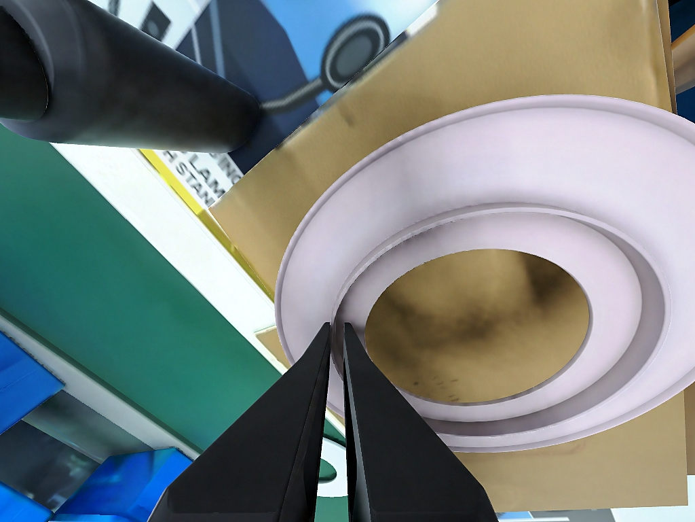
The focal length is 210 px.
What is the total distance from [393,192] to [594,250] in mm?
77

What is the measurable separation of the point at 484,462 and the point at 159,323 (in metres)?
0.434

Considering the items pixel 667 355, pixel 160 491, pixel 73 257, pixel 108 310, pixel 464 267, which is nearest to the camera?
pixel 667 355

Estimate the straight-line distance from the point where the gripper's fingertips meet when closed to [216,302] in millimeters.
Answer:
164

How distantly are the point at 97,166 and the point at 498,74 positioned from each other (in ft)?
0.938

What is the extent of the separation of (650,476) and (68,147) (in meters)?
0.647

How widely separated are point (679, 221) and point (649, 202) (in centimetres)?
1.4

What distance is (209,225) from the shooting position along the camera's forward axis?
0.570 ft

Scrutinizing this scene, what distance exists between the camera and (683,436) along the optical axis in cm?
19.8

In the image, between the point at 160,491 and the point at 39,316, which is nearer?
the point at 39,316

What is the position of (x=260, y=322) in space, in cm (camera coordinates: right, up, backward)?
(-8.9, -6.4, -21.3)

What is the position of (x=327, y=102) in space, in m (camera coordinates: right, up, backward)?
(-0.012, 0.095, -0.124)

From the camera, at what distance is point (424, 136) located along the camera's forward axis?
68 millimetres

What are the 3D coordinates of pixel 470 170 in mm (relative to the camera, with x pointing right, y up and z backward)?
(42, 31, -70)

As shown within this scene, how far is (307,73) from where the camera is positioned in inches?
4.82

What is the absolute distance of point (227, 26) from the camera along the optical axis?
0.118 m

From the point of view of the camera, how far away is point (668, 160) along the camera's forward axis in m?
0.063

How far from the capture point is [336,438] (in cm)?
30.1

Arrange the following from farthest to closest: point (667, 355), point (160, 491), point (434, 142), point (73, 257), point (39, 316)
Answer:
point (160, 491) > point (39, 316) > point (73, 257) > point (667, 355) > point (434, 142)

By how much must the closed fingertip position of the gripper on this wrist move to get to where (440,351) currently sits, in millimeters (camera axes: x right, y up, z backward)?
(93, -48, -86)

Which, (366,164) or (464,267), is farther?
(464,267)

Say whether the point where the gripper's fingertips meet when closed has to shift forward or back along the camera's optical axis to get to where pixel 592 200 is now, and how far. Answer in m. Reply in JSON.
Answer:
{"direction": "back", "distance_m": 0.037}

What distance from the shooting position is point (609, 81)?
4.13 inches

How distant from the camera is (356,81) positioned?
0.388 ft

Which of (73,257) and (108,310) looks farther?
(108,310)

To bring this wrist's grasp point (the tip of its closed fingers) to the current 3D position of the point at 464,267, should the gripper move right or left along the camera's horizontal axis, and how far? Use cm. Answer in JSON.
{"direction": "right", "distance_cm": 9.4}

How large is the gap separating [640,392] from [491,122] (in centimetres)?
15.2
